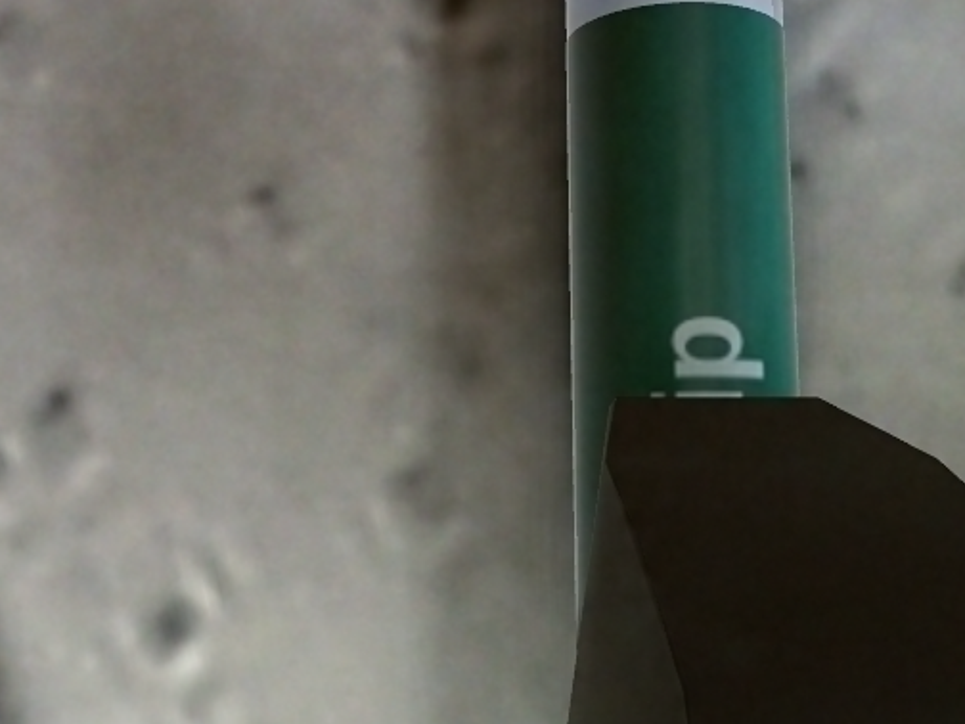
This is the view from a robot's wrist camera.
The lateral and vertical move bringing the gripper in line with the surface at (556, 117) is 18 mm to the right and 3 mm up.
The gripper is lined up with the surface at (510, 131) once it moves 14 mm to the right and 2 mm up.
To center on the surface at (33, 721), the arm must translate left.
